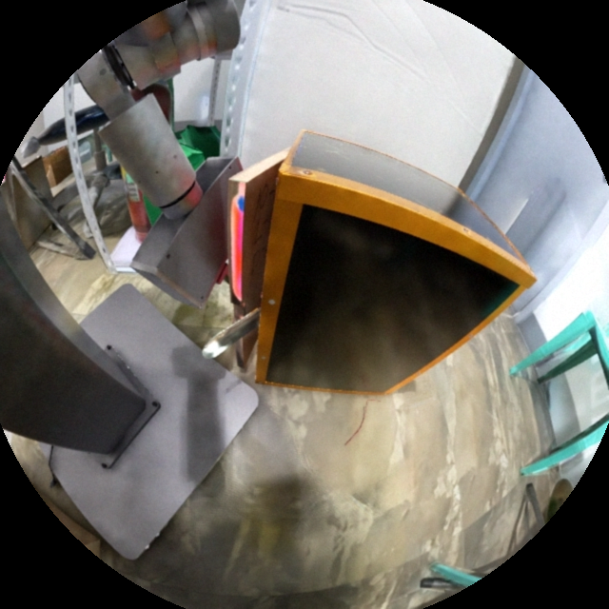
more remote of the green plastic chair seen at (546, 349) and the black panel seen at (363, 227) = the green plastic chair
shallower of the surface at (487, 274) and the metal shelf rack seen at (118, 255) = the surface at (487, 274)
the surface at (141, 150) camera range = 9.9 centimeters
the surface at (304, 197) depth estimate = 14.0 centimeters
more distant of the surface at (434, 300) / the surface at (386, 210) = the surface at (434, 300)
